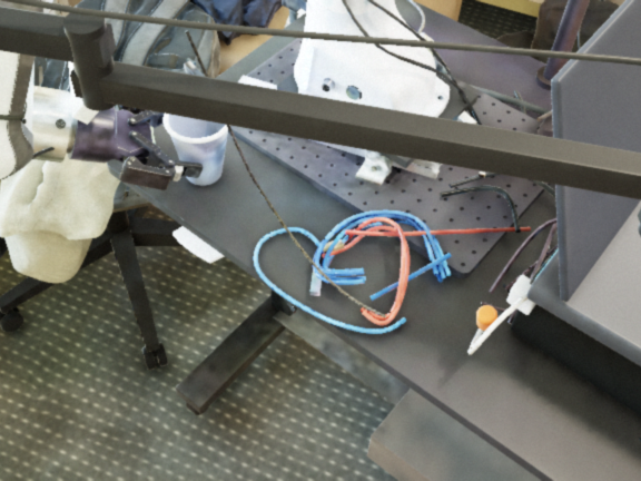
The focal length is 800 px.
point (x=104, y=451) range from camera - 156 cm
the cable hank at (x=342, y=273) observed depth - 95 cm
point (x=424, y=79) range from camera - 105 cm
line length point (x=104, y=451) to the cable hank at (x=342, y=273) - 86 cm
